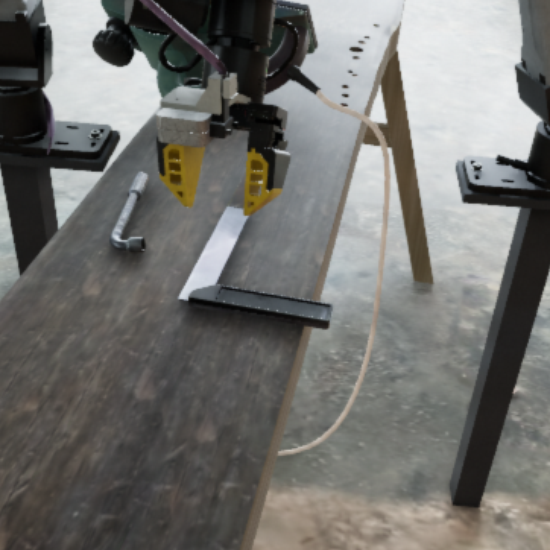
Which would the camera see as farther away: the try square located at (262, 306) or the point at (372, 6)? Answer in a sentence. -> It would be the point at (372, 6).
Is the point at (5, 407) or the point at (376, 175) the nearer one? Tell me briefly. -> The point at (5, 407).
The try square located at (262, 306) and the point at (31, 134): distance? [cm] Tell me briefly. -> Close to 38.1cm.
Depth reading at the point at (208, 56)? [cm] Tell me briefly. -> Roughly 59.1cm from the viewpoint.
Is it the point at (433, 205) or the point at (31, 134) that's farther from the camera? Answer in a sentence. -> The point at (433, 205) is deeper.
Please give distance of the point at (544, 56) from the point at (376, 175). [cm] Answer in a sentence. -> It's about 141.9cm.
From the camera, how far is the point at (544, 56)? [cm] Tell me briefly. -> Somewhere near 75.6cm.
